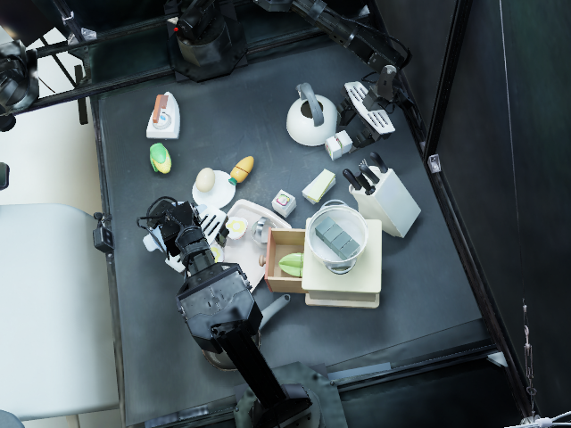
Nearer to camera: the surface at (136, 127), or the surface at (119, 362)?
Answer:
The surface at (119, 362).
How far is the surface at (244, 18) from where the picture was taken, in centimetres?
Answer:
158 centimetres.
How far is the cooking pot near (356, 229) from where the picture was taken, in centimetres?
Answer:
118 centimetres.
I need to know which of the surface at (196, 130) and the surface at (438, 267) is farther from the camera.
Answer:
The surface at (196, 130).
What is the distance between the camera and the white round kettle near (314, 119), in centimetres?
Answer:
132 centimetres.
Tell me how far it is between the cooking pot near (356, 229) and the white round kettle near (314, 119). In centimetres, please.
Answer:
29 centimetres.
